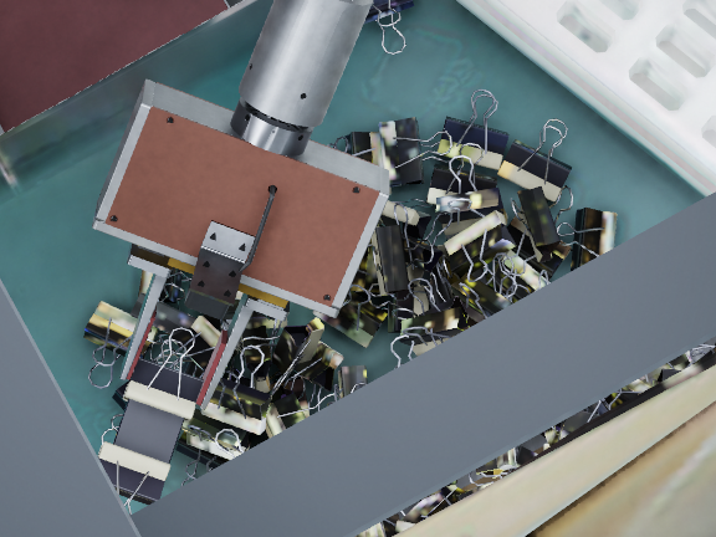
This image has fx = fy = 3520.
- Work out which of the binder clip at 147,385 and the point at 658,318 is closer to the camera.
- The point at 658,318.
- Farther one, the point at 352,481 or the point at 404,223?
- The point at 404,223.
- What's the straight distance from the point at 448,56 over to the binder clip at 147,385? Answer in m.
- 0.35 m.
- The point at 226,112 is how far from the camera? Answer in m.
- 2.04 m.
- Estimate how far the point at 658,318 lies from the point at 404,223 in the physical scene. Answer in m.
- 1.14 m.
